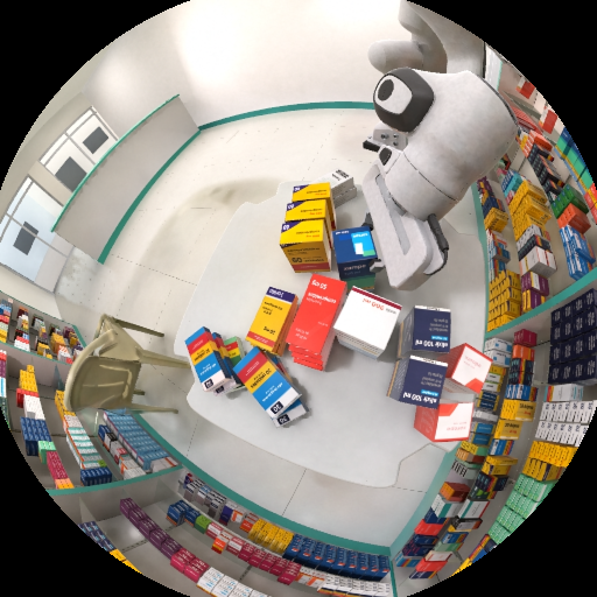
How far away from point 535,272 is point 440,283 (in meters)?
0.719

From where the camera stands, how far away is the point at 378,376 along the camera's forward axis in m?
0.378

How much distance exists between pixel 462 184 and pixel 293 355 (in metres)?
0.352

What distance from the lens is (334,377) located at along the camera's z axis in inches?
15.68

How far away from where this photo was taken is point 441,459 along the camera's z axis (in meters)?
0.758

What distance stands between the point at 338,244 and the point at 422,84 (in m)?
0.258

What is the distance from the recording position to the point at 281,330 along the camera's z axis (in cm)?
39.7

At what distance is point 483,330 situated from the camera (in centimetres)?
34.4

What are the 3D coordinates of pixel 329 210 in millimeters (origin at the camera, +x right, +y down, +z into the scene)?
(68, -193, 451)

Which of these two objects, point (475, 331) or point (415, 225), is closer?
point (415, 225)

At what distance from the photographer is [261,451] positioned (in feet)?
3.330

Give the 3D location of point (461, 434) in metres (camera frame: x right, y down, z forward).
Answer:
(0.231, 0.193, 0.207)

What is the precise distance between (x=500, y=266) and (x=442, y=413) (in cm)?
119.5

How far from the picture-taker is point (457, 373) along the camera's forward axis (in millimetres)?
242

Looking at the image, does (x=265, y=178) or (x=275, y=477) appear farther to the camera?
(x=265, y=178)

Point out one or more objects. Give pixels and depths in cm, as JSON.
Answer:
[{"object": "blue yellow red box", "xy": [283, 393], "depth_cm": 36.2}, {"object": "red medicine box", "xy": [317, 304], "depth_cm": 33.3}, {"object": "red white box", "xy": [436, 422], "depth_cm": 22.7}, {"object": "small yellow box", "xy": [259, 335], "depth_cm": 40.0}, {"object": "plastic chair", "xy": [112, 388], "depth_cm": 69.3}]

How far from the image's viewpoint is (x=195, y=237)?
1755mm

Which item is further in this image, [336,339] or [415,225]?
[336,339]
